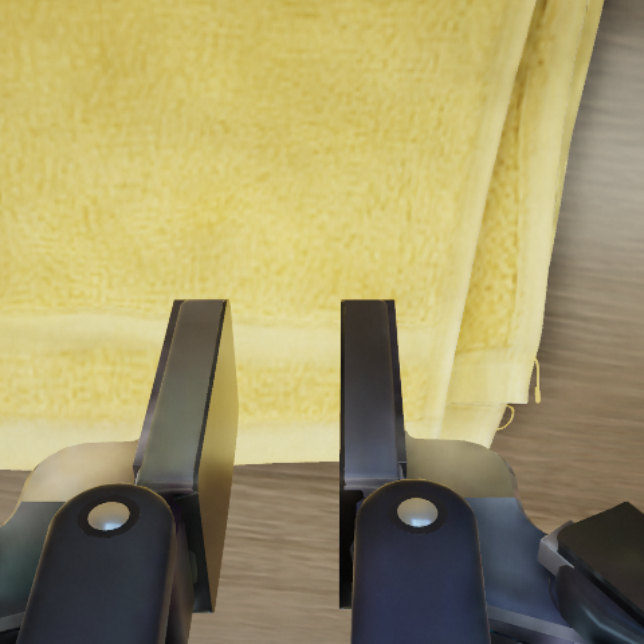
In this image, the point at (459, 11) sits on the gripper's right.
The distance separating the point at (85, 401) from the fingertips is 9.7cm.
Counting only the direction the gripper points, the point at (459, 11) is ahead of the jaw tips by 6.2cm.
